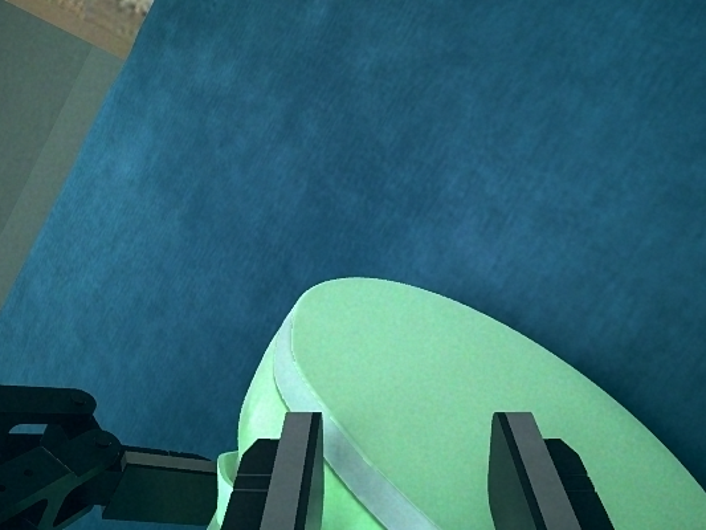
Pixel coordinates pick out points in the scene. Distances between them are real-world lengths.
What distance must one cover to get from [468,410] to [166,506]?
0.104 metres

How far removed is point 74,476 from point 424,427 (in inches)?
3.91

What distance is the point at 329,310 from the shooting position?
21.3 centimetres

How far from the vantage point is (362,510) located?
15.6cm

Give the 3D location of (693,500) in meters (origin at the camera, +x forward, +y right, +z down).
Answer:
(0.220, 0.102, 0.071)

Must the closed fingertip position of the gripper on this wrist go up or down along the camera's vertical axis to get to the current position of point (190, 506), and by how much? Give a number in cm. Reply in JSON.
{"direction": "down", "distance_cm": 3.9}

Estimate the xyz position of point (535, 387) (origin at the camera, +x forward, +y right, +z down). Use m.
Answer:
(0.237, 0.059, 0.039)

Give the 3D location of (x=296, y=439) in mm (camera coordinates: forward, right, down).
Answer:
(131, -10, 31)

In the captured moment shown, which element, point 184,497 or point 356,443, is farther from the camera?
point 184,497

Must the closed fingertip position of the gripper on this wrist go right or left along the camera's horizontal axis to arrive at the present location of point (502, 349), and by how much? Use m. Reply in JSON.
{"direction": "right", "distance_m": 0.041}

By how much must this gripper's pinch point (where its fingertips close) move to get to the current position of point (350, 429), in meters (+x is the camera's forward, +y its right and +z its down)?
(0.023, -0.011, -0.003)

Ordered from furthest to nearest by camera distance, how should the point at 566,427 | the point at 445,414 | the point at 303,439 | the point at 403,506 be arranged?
the point at 566,427 > the point at 445,414 > the point at 403,506 > the point at 303,439

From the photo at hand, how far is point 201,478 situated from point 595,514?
14.9 centimetres

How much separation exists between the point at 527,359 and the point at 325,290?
0.080 metres

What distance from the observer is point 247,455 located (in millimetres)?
133

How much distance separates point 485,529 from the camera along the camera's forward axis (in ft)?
0.510

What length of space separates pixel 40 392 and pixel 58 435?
0.014m

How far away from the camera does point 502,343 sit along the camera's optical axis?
25.7 cm

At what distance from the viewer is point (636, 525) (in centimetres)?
19.0

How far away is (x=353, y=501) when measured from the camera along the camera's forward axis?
0.158 meters

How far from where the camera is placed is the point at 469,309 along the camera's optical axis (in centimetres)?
27.1

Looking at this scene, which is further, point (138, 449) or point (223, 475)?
point (138, 449)

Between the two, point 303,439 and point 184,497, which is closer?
point 303,439

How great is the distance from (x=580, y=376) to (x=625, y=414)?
2.0cm

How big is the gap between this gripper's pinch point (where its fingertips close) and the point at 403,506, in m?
0.015

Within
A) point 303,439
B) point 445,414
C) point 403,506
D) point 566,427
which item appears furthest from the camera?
point 566,427

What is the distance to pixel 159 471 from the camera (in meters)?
0.227
